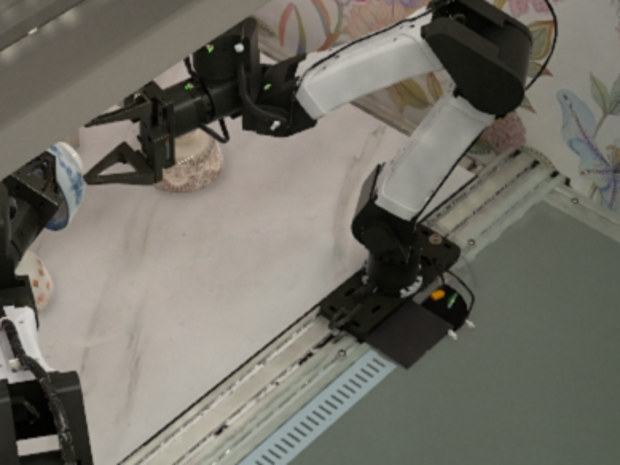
Question: What is the depth value of point <399, 279>? (Unit: feet) Leave out the unit.
Answer: 7.0

Question: depth of point <182, 443>
(Unit: feet) Leave out the unit.
Answer: 6.5

Question: Estimate the distance from the camera to point <298, 316>. (Unit: feet) Leave out the unit.
Answer: 7.0

Question: How far are point <343, 174> and point <437, 287> from each other? (Unit: feet) Leave out the unit.
Answer: 0.7

Question: In this photo, does point <437, 287> lie less than 10 feet from the point the shot was taken from? Return a boolean.
Answer: True

Question: I need the actual distance from point <537, 37> to point <182, 443>, not the on-screen one. (Unit: feet) Leave out the unit.
Answer: 2.3

Question: How far away does point <343, 174> sit from the point where this was shot? (Unit: feet) Leave out the unit.
Answer: 7.6

Question: Depth estimate for point <537, 37>, please. (Unit: feet) Leave out the unit.
Answer: 7.4

